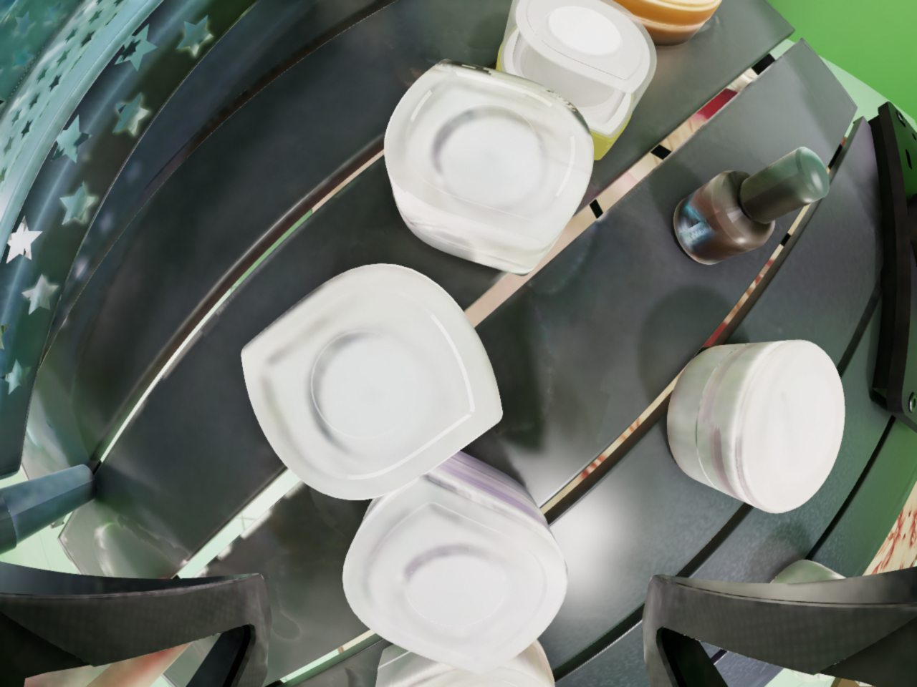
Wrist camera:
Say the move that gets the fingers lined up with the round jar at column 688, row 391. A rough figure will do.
Right: 7 centimetres / up: 4 centimetres
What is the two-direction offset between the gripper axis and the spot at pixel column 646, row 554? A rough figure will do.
Right: 7 centimetres / down: 2 centimetres
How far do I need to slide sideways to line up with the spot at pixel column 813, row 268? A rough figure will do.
Right: 16 centimetres
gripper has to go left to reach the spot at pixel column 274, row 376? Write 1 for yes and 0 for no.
1
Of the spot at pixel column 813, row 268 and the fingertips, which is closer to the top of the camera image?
The spot at pixel column 813, row 268
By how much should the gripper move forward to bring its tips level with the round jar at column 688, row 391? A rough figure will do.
4 centimetres
